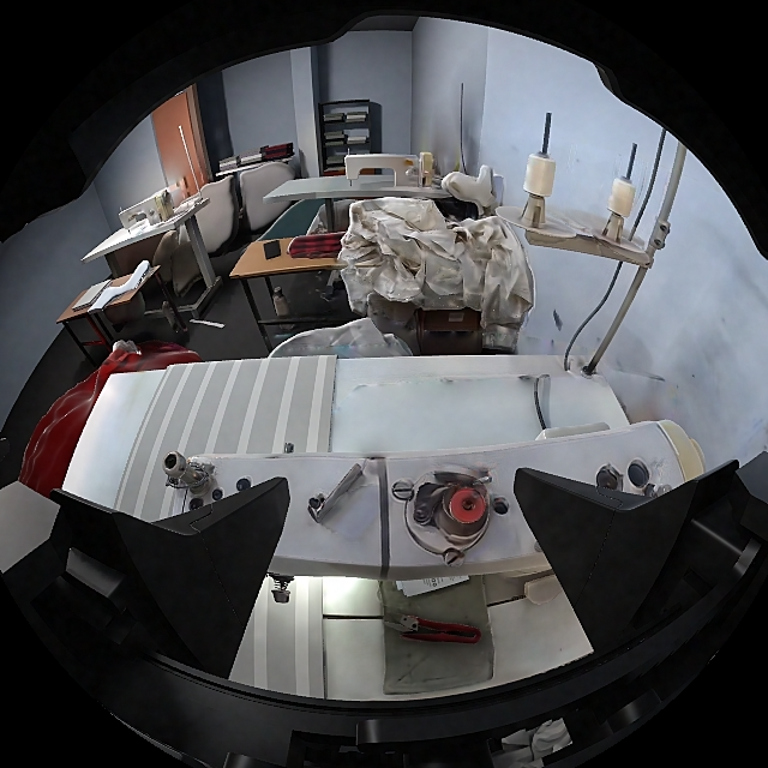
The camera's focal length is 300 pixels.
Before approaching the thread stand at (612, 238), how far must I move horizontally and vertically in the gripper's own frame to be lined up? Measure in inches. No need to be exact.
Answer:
right by 12, up by 8
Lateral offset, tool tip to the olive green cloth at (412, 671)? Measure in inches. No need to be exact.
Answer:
right by 1
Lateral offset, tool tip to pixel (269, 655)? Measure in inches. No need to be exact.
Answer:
left by 6
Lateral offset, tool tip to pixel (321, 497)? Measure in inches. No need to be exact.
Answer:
left by 2
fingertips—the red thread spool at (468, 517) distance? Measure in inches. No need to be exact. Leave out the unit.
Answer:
3
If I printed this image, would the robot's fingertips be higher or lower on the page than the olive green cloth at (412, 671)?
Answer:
higher
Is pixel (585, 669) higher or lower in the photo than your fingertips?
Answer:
lower
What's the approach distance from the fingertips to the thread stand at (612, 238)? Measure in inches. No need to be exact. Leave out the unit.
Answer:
8
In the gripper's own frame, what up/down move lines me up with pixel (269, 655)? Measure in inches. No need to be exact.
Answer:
down by 12
